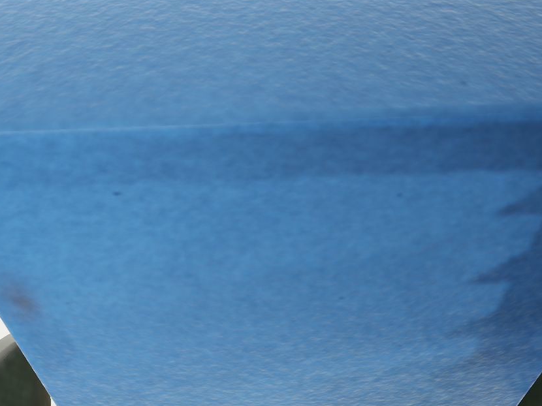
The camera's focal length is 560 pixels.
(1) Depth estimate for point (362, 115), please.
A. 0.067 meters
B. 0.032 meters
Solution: B. 0.032 meters
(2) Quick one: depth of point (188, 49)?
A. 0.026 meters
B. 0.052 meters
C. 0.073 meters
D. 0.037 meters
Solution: D. 0.037 meters
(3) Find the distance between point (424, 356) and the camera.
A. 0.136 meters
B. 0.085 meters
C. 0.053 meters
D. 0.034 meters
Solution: C. 0.053 meters
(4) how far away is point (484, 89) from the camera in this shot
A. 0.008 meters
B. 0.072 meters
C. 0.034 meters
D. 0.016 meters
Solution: C. 0.034 meters
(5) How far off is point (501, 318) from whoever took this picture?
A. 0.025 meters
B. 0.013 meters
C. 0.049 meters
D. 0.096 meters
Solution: C. 0.049 meters
